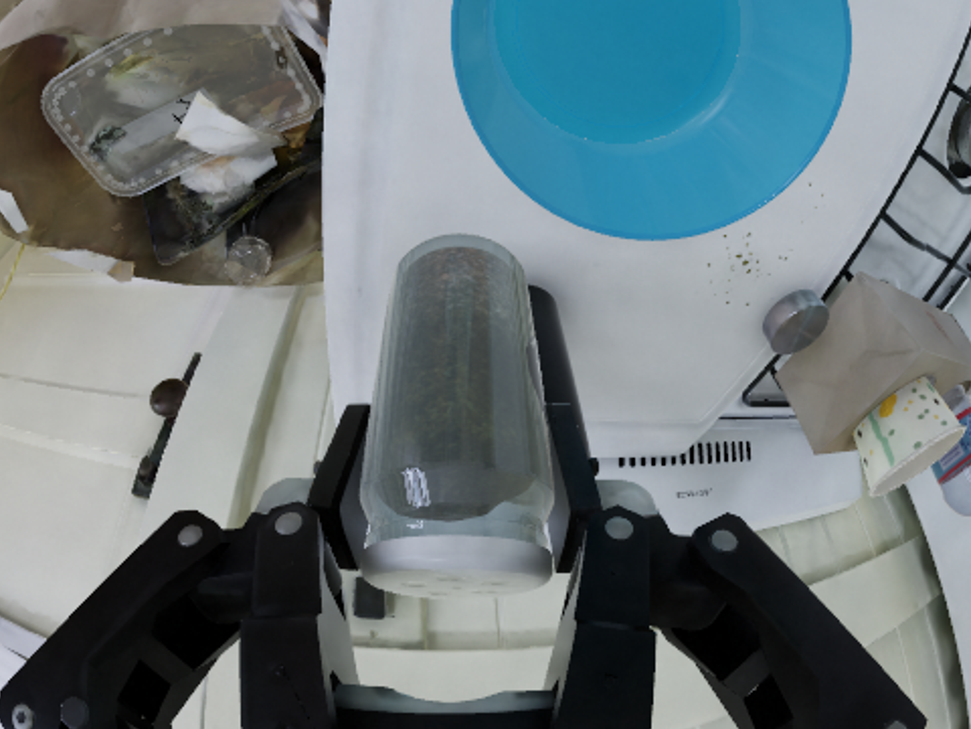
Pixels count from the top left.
[request] How far is it from the fingertips to the brown container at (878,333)? Answer in cm. Round it.
[reply] 28 centimeters
[request] What lateral offset do the fingertips have to make up to be aligned with the blue bowl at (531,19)? Answer in cm. Round it.
[reply] right: 2 centimeters
[request] What's the fingertip-to-target distance if the target is the stove grate at (937,254)? Answer in cm. Round it.
[reply] 40 centimeters
[request] tell me up or down in the wrist image to point at the patterned paper cup at (919,430)
[reply] down
[request] Would the gripper still be short of the patterned paper cup at (919,430) after advancing 7.2 centimeters in the direction it points?
[reply] no
[request] Is the blue bowl higher or lower than the gripper's aim point in the wrist camera, and by what distance? Answer in cm. Round it.
[reply] up: 11 centimeters
[request] Forward gap along the approach axis between gripper tips and the blue bowl? Answer in cm. Round it.
[reply] 6 centimeters
[request] Does the patterned paper cup at (919,430) sit on the left-hand side of the gripper in this picture?
[reply] no
